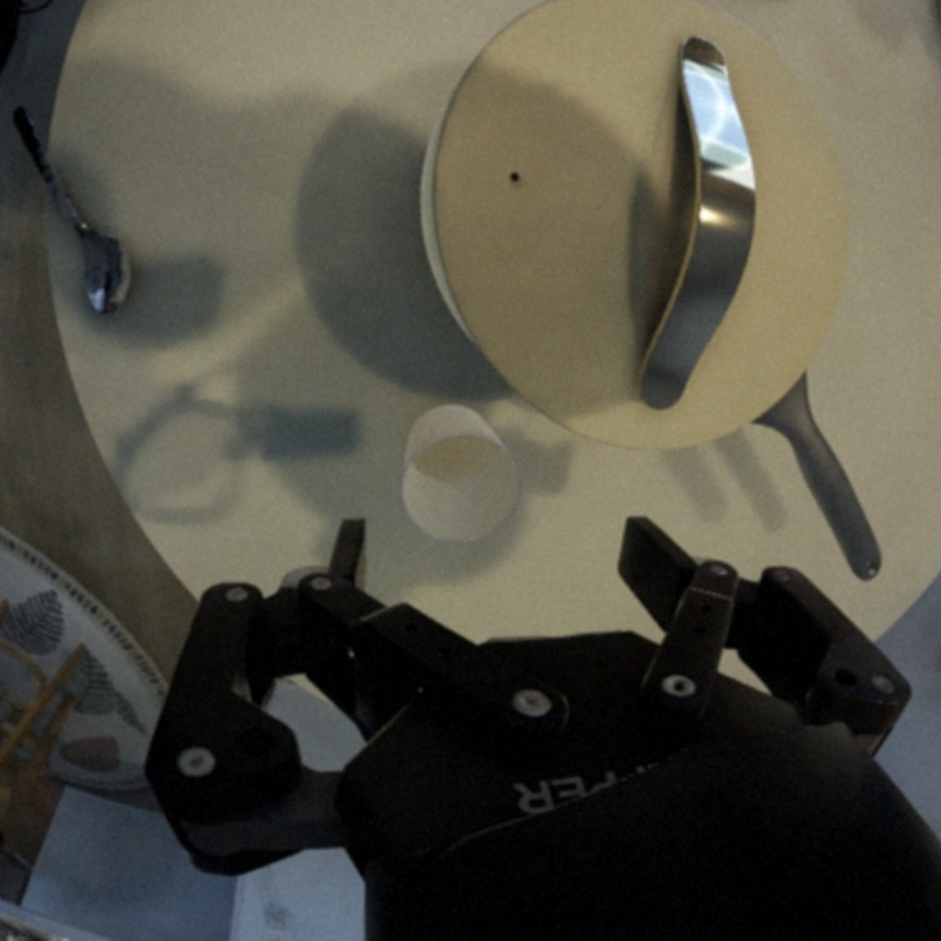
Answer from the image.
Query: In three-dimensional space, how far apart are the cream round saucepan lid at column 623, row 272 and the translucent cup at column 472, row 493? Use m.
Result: 0.189 m.
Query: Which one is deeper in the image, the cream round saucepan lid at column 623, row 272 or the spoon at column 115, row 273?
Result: The spoon.
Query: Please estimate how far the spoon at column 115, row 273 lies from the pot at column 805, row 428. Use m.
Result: 0.413 m.
